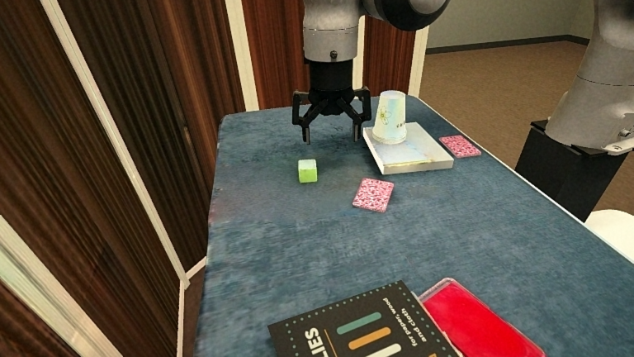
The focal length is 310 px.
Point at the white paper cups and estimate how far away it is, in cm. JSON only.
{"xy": [390, 125], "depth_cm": 68.2}
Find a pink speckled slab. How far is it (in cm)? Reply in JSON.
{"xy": [371, 196], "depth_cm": 58.1}
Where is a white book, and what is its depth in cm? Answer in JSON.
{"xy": [410, 154], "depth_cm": 66.6}
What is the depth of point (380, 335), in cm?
34.2
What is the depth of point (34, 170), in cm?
52.4
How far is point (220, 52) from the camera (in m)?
1.114
